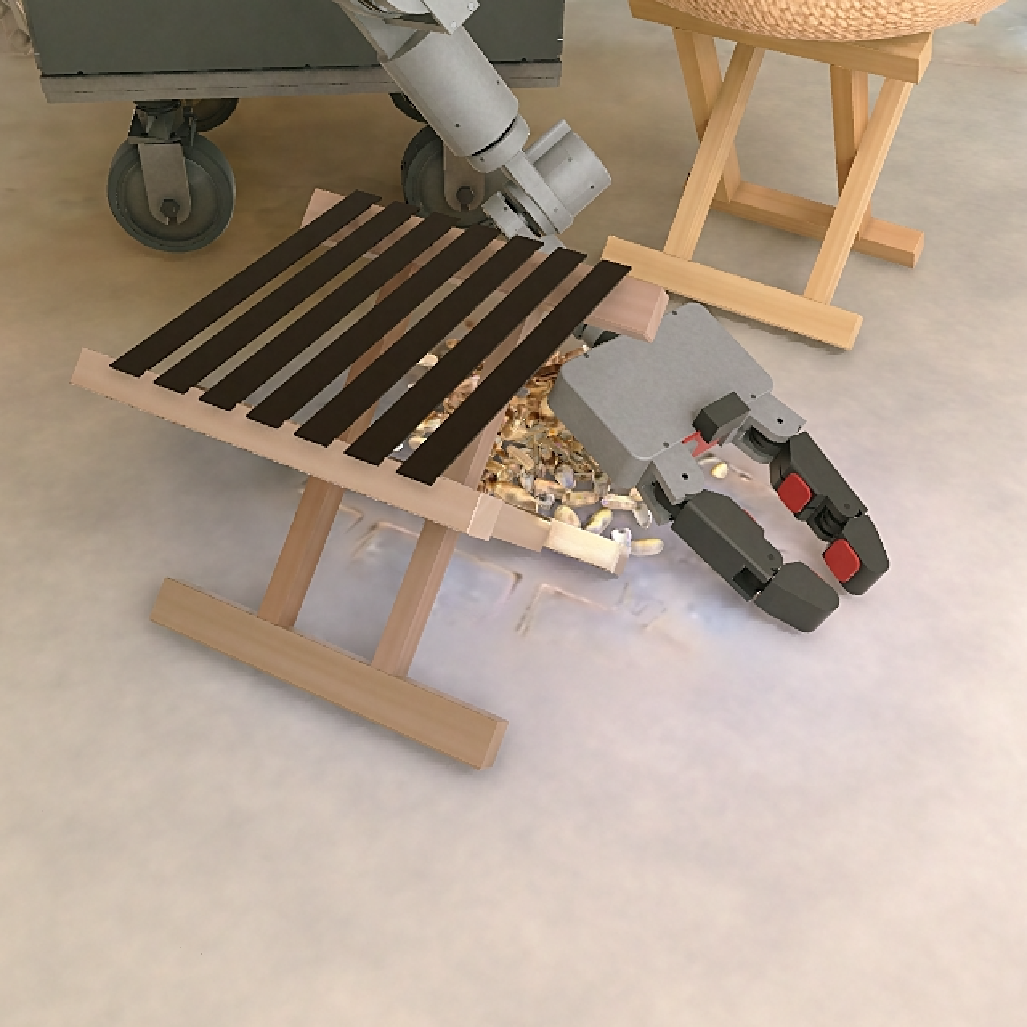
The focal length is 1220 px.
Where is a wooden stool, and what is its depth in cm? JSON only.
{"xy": [331, 466], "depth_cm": 73.1}
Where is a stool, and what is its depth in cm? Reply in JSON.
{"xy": [703, 73], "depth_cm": 128.8}
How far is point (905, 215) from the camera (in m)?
1.559
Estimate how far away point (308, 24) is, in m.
1.185
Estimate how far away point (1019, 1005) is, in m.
0.765
